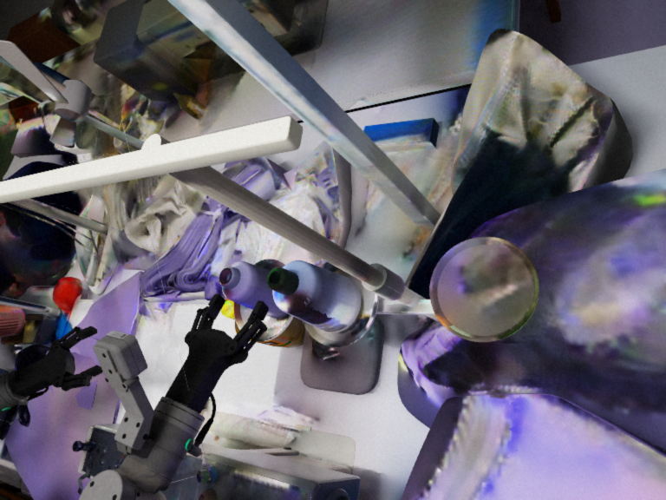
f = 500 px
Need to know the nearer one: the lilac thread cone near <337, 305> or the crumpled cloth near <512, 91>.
lilac thread cone
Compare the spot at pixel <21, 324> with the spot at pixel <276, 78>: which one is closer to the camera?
spot at pixel <276, 78>
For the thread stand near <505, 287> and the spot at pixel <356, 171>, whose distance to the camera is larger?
spot at pixel <356, 171>
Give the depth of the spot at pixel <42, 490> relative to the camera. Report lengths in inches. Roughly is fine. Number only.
49
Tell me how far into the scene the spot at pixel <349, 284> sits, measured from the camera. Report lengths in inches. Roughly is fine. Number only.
25
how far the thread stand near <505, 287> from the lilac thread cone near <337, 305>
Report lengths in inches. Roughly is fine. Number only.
8
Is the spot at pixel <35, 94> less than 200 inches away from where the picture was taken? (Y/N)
Y
